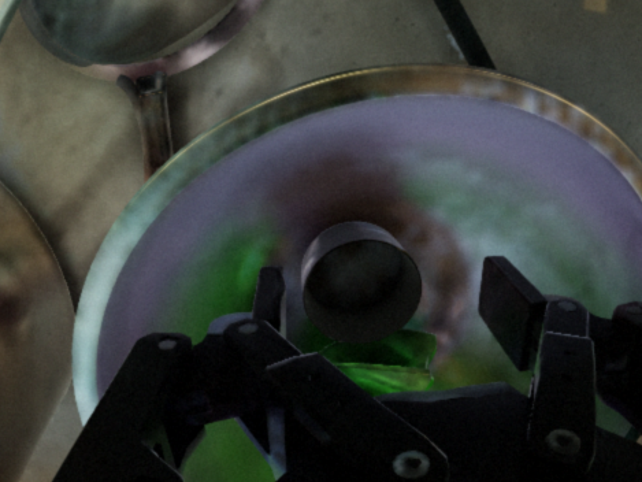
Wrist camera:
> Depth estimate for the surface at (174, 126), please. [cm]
18.4
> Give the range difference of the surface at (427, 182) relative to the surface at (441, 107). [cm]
5.2
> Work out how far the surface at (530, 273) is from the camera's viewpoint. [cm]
19.7
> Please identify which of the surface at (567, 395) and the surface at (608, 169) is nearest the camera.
surface at (567, 395)
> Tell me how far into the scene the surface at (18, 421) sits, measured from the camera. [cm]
14.4
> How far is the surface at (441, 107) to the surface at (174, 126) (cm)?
10.0
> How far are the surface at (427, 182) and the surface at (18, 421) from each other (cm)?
17.0
